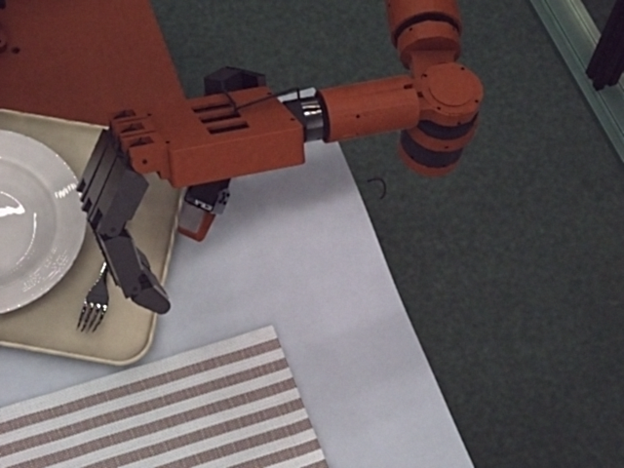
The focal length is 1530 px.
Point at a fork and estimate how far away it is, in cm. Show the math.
Pixel: (99, 295)
Edge pixels: (86, 294), (109, 301)
Size in the image = √((109 - 86)² + (301 - 294)²) = 24 px
Actual size ≈ 2.4 cm
Distance from the camera = focal length · actual size / size in the image = 1530 · 2.4 / 24 = 153.0 cm
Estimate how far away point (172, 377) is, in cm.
152.4
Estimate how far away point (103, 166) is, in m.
1.37
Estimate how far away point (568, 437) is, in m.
2.22
